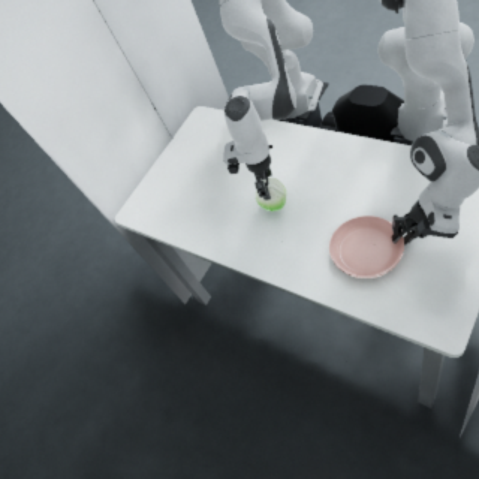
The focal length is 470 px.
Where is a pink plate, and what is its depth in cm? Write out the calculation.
Pixel: (357, 238)
Edges: (329, 246), (404, 246)
Span in the image = 404 - 329 = 75 px
Physical span ≈ 20.2 cm
Distance = focal length * physical span / span in the image = 470 * 20.2 / 75 = 126.6 cm
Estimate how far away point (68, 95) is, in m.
1.402
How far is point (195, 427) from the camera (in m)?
1.973
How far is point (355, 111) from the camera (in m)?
1.685
